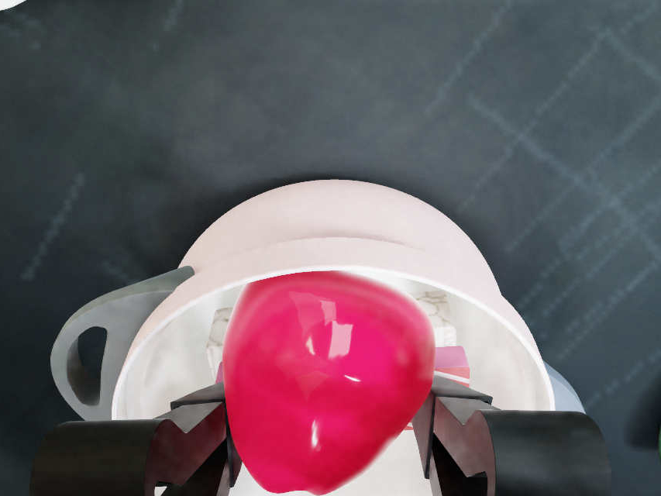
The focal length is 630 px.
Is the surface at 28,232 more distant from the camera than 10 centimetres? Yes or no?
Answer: yes
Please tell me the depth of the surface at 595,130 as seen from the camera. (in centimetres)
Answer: Looks like 17.8 centimetres.
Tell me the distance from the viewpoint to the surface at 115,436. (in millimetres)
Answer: It's about 112 millimetres away.
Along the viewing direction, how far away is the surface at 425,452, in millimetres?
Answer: Depth: 163 millimetres.
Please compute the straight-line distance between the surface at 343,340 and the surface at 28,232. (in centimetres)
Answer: Around 12.2 centimetres.
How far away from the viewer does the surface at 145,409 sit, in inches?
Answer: That's 6.9 inches.
